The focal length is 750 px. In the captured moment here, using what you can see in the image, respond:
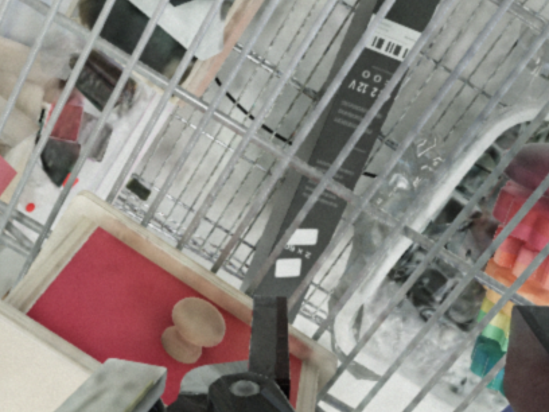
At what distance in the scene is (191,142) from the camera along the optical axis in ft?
1.11

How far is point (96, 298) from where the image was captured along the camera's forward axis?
0.30 meters

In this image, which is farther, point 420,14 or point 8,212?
point 420,14

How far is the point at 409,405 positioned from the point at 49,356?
19.5cm

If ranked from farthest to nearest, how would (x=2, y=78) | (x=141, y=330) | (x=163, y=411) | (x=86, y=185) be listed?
(x=86, y=185) → (x=2, y=78) → (x=141, y=330) → (x=163, y=411)

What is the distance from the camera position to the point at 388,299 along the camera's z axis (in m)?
0.88

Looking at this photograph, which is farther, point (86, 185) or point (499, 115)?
point (86, 185)

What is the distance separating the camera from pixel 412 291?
855 mm

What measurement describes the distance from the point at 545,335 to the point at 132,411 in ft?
0.28

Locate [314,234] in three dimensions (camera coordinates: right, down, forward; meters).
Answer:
(0.046, 0.034, 0.873)

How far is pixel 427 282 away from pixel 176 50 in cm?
38.8

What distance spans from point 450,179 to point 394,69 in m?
0.13

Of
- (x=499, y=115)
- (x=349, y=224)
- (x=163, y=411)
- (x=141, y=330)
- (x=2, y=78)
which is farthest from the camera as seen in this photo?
(x=499, y=115)

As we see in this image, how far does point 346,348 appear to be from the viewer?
0.88 meters

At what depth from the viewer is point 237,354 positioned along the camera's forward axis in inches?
13.08

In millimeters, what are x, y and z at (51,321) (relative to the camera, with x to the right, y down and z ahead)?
(-83, 43, 278)

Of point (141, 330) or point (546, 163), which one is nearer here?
point (141, 330)

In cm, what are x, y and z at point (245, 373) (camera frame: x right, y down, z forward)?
(-0.5, 2.8, 12.4)

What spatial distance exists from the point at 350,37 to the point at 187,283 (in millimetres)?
558

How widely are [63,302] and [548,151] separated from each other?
0.56 meters

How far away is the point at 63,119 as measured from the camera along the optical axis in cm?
70.1

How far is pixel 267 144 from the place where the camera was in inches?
13.28

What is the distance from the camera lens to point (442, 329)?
0.89 m
